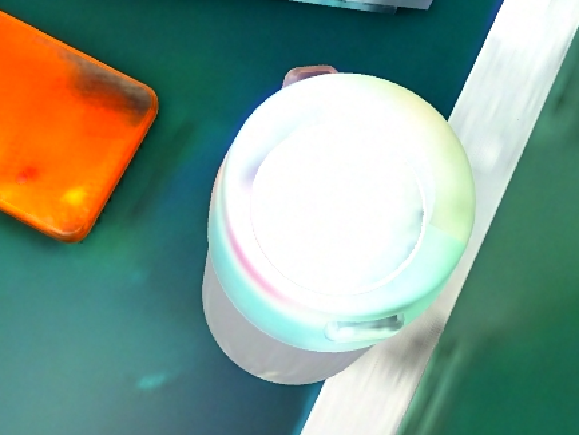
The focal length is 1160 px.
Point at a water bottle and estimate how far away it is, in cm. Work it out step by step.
Location: (312, 267)
Edge pixels: (271, 336), (408, 89)
Span in the image = sqrt((408 - 271)^2 + (336 - 89)^2) = 282 px
Physical span: about 9.8 cm
Depth = focal length * physical span / span in the image = 1160 * 9.8 / 282 = 40.3 cm
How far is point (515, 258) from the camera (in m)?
0.565
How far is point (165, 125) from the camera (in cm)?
57.2
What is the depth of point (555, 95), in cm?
59.2
